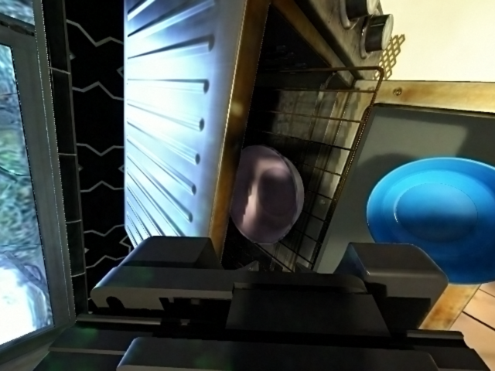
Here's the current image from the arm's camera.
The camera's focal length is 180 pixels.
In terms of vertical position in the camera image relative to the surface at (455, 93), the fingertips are further down.
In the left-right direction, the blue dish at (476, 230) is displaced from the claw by 7.6 in to the right.
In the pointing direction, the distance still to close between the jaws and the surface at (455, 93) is 4.1 in.
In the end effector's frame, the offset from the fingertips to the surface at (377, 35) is 3.9 in to the right, 7.3 in up and 5.2 in forward.
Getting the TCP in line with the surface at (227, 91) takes 1.4 in to the left and 5.2 in up.
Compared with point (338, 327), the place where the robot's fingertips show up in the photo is higher.
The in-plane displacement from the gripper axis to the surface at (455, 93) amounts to 7.0 in to the right and 5.2 in up.
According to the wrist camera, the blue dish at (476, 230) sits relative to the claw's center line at 0.5 in up.
